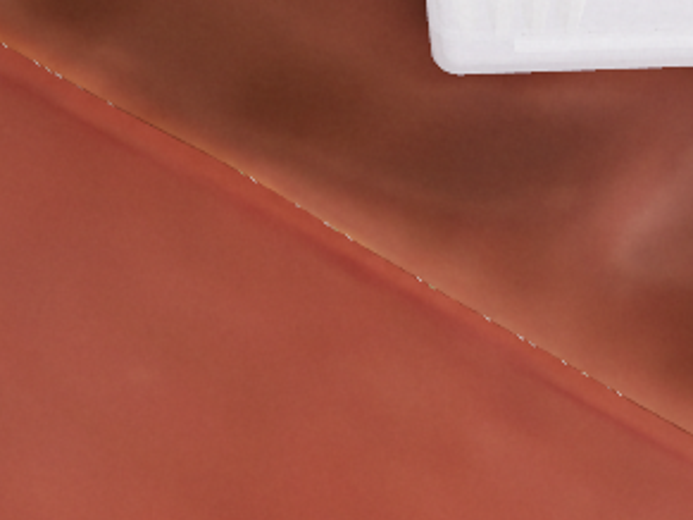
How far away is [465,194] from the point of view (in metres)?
0.21

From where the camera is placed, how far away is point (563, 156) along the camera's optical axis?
0.21 meters

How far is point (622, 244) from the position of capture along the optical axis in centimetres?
20.3

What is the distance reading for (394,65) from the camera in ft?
0.71

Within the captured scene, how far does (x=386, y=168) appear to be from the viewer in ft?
0.68

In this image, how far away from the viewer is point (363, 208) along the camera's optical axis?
206 millimetres

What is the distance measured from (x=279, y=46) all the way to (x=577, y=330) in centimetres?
6.1

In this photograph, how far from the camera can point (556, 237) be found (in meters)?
0.20

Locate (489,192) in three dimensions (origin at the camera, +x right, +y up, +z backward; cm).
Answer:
(2.0, 1.0, -20.6)

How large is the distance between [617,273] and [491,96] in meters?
0.03

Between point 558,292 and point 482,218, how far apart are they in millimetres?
15

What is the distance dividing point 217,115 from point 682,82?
6.8 centimetres

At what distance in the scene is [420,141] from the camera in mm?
209

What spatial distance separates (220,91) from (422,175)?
3.2cm

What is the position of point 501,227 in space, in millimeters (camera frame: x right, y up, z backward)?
(22, 5, -204)

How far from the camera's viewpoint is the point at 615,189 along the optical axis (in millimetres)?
207

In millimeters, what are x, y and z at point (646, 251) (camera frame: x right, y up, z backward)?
(42, 1, -201)
